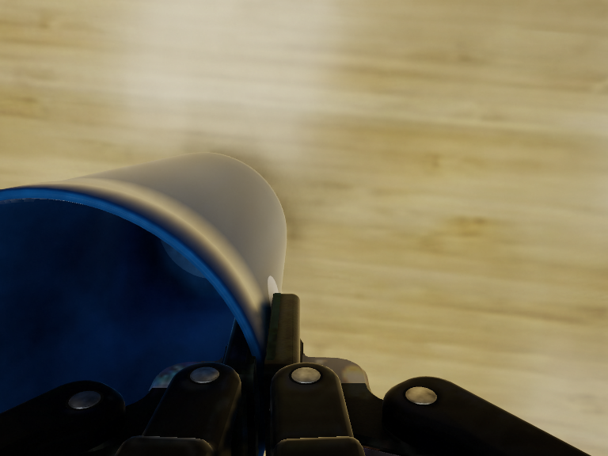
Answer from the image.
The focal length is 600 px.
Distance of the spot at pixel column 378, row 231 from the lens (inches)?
9.6 inches
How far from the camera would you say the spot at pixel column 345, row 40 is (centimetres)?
22.7 centimetres
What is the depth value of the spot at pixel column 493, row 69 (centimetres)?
22.3 centimetres
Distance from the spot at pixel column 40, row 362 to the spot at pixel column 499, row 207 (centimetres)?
17.1 centimetres
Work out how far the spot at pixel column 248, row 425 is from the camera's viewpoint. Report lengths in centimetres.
11.1 centimetres
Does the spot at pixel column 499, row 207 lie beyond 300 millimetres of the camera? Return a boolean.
False
